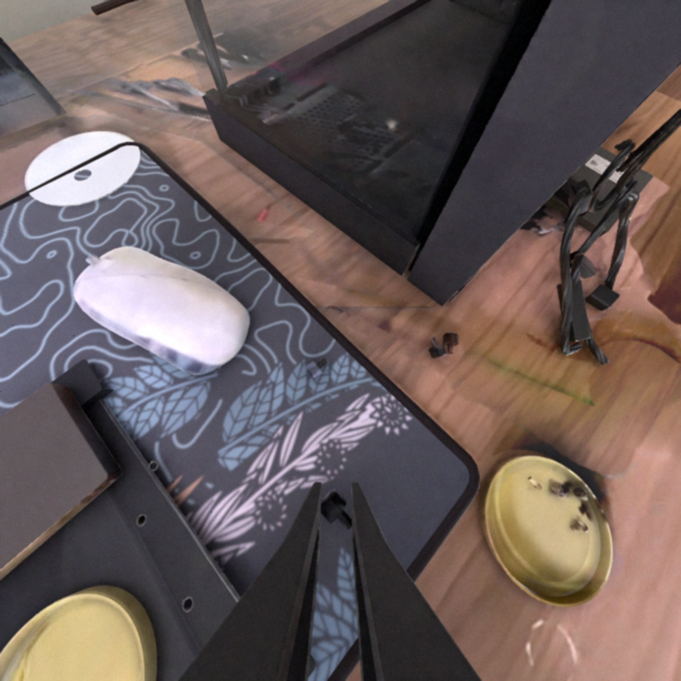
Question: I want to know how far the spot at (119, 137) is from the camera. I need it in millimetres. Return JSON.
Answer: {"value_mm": 225}

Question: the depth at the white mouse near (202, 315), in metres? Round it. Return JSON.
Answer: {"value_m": 0.14}

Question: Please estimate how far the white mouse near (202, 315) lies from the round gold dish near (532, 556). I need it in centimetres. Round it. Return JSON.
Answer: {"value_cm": 23}

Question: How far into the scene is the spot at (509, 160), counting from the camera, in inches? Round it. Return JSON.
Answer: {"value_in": 3}

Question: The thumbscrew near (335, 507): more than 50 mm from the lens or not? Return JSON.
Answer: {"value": true}

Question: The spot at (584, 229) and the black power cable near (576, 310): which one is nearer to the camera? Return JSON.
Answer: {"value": "black power cable near (576, 310)"}

